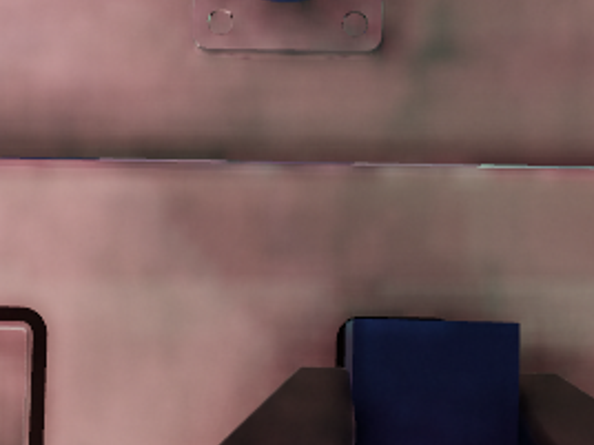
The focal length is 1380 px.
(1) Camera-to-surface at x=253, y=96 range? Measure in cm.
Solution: 12.9
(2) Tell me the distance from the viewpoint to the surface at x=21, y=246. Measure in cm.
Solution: 11.9
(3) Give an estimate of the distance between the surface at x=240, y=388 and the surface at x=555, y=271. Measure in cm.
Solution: 2.9
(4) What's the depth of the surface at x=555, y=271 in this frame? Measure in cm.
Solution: 11.8
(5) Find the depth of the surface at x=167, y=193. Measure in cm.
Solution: 11.9
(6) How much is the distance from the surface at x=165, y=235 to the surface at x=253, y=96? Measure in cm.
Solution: 1.8
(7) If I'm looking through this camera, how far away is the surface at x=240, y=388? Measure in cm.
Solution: 11.7
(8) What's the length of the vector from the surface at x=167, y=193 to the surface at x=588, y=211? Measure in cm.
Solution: 3.6
